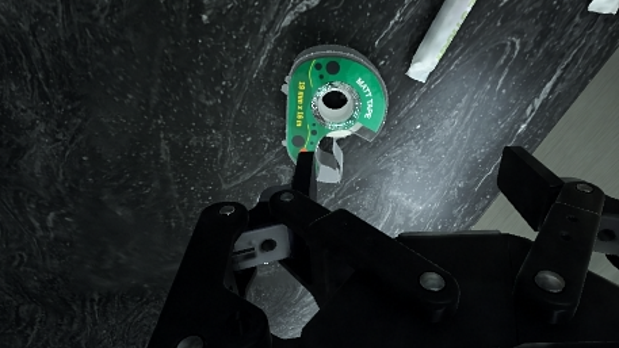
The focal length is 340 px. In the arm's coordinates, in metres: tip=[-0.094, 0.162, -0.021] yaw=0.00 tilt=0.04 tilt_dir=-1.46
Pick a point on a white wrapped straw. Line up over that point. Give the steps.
White wrapped straw: pixel (454, 6)
Spot straight below the gripper: (383, 104)
Error right in the image ~ 0.044 m
Error up in the image ~ 0.060 m
Image right, in the arm's axes = (cos(yaw), sin(yaw)) = (cos(0.00), sin(0.00)) = (1.000, 0.000)
Image up, in the arm's axes = (-sin(yaw), cos(yaw)) = (0.000, 1.000)
Move = error right * image right + error up * image up = 0.044 * (1.000, 0.000) + 0.060 * (0.000, 1.000) = (0.044, 0.060) m
New position = tip + move = (-0.094, 0.162) + (0.044, 0.060) = (-0.050, 0.222) m
Length of the move = sqrt(0.044**2 + 0.060**2) = 0.074 m
Lined up before the move (within 0.02 m)? 0.074 >= 0.02, so no
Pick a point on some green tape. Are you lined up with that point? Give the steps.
Green tape: pixel (354, 83)
Spot straight below the gripper: (383, 104)
Error right in the image ~ -0.020 m
Error up in the image ~ 0.015 m
Image right, in the arm's axes = (cos(yaw), sin(yaw)) = (cos(0.00), sin(0.00)) = (1.000, 0.000)
Image up, in the arm's axes = (-sin(yaw), cos(yaw)) = (0.000, 1.000)
Move = error right * image right + error up * image up = -0.020 * (1.000, 0.000) + 0.015 * (0.000, 1.000) = (-0.020, 0.015) m
New position = tip + move = (-0.094, 0.162) + (-0.020, 0.015) = (-0.114, 0.177) m
Length of the move = sqrt((-0.020)**2 + 0.015**2) = 0.025 m
Lined up (within 0.02 m)? 0.025 >= 0.02, so no
